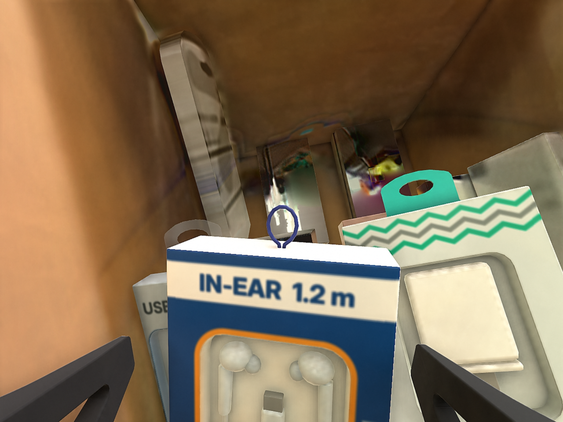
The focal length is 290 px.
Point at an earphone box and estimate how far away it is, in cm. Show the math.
Location: (337, 337)
Endpoints: (167, 313), (397, 313)
Span in pixels = 397 - 167 = 230 px
Actual span ≈ 8.8 cm
Distance = focal length × actual span / span in pixels = 290 × 8.8 / 230 = 11.1 cm
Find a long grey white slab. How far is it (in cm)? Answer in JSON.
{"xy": [210, 157], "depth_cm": 21.2}
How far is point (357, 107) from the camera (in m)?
0.421
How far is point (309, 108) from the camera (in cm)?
40.4
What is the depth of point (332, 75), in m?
0.343
